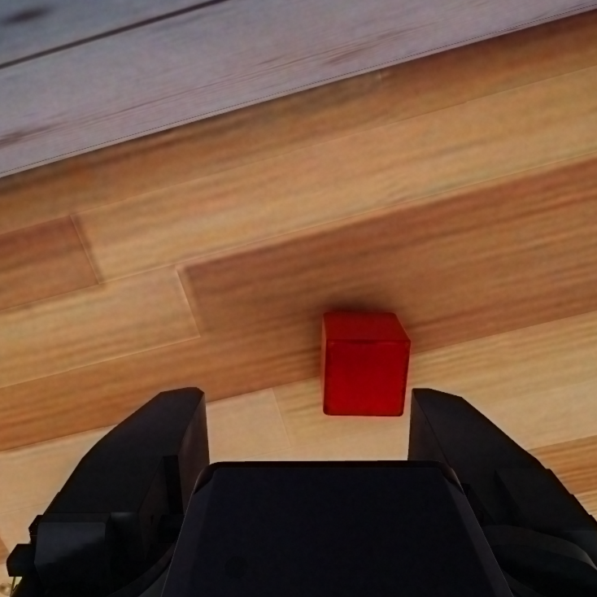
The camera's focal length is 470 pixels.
Q1. Estimate the real-world distance between point x=470, y=434 and the red cube located at x=359, y=387. Measure in millimeters.
A1. 70 millimeters.

Q2. Is point x=470, y=434 more remote from the camera than the red cube located at x=359, y=387?
A2. Nope.

Q3. distance from point x=581, y=150 to point x=469, y=117 (millimeters)?
A3. 43 millimeters.

